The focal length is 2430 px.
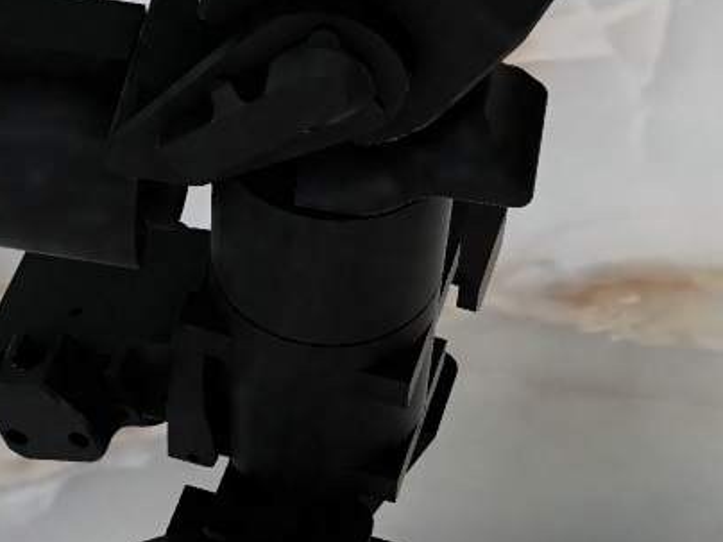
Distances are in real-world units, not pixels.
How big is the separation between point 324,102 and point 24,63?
0.287 feet

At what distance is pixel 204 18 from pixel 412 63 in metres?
0.04

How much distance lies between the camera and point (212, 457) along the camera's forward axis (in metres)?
0.62

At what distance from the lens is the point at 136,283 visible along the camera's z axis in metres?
0.62

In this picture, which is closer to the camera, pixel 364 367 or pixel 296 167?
pixel 296 167

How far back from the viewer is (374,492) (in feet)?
2.04

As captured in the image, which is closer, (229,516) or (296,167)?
(296,167)

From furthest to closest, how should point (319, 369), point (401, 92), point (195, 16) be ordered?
point (319, 369) → point (195, 16) → point (401, 92)

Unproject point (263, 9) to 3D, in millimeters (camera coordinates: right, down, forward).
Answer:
(-20, -53, 492)

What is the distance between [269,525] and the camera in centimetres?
61.6

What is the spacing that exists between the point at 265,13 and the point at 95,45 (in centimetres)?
6.6

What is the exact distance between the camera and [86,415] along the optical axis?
60.2 cm

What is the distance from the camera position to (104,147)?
21.51 inches

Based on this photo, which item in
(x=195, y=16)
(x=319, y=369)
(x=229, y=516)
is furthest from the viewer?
(x=229, y=516)

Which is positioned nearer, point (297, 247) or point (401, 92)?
point (401, 92)

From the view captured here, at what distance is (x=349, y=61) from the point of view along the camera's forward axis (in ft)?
1.60

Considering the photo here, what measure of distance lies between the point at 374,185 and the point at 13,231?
0.09m

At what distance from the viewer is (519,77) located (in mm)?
556

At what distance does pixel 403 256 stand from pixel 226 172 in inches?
2.22

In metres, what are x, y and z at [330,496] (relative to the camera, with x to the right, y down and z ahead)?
(-0.008, 0.058, 0.625)

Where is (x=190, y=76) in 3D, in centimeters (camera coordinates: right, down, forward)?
(-3.5, -4.0, 50.5)

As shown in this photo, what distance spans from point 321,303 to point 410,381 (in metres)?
0.04

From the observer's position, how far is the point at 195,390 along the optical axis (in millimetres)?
605
